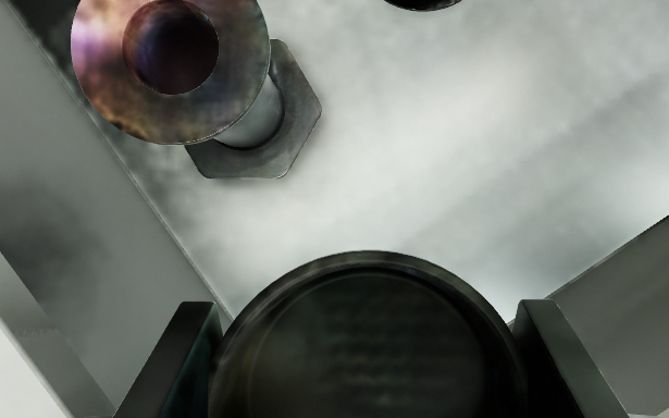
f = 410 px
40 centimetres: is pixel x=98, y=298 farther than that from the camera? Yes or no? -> No
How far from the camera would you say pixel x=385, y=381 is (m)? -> 0.098 metres
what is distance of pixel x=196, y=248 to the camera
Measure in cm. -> 32.0 centimetres
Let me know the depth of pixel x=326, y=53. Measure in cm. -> 31.2 centimetres
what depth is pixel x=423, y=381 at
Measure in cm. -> 9.7 centimetres
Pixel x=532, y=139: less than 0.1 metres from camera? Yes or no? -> No
